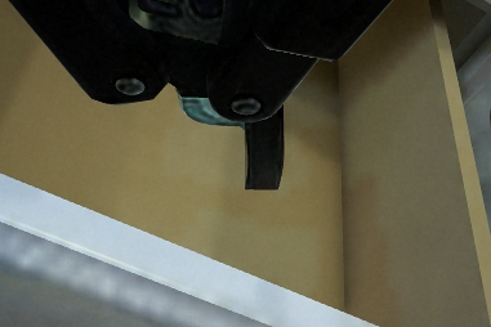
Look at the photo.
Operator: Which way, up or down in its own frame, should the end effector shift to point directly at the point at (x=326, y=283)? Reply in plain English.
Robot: The gripper should go up.
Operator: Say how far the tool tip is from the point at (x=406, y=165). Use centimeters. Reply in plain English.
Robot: The gap is 25.6 centimetres.
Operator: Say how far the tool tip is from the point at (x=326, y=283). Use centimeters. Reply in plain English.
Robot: The gap is 25.9 centimetres.
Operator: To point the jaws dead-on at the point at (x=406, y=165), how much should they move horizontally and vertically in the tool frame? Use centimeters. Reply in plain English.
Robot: It's 6.1 centimetres to the right and 10.1 centimetres up in the gripper's frame.
